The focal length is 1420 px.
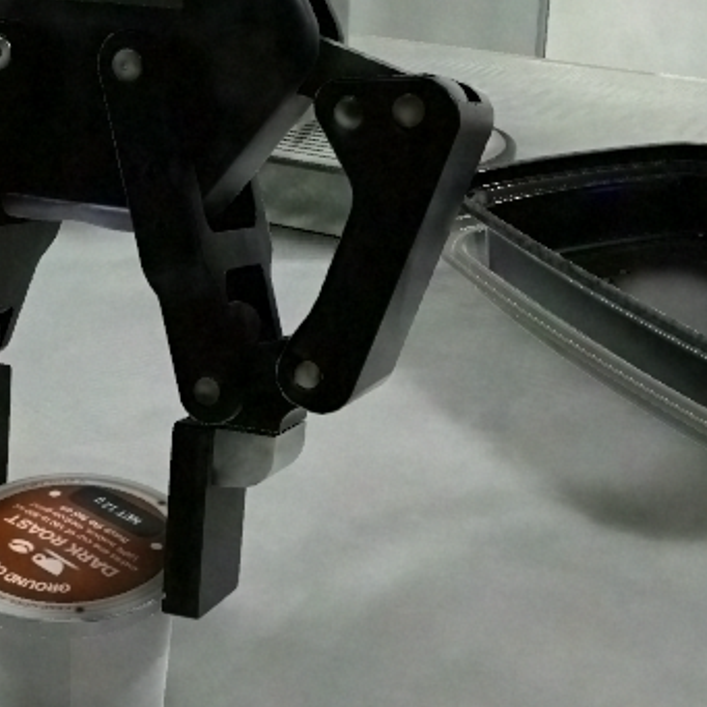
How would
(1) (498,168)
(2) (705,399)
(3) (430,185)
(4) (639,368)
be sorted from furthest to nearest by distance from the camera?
(1) (498,168)
(4) (639,368)
(2) (705,399)
(3) (430,185)

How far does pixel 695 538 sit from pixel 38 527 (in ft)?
0.645

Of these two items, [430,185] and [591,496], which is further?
[591,496]

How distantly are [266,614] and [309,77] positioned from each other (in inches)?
6.21

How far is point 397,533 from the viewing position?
0.390 meters

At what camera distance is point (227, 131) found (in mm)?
243

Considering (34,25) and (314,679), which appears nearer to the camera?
(34,25)

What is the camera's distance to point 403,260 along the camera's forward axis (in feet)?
0.772

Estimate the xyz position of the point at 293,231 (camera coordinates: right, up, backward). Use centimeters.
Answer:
(-2.6, 5.2, -61.3)

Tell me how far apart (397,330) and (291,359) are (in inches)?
0.85

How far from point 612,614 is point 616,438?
0.098 m

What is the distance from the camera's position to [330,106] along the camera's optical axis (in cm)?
23.5

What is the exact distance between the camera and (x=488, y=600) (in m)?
0.362

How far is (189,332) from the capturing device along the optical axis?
248 millimetres

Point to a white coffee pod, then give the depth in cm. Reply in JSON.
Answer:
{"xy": [36, 550], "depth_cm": 26.7}

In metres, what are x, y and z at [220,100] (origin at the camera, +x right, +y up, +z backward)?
(-0.023, 0.043, -0.243)

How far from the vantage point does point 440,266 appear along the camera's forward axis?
578 mm

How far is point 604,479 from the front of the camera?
42.1 cm
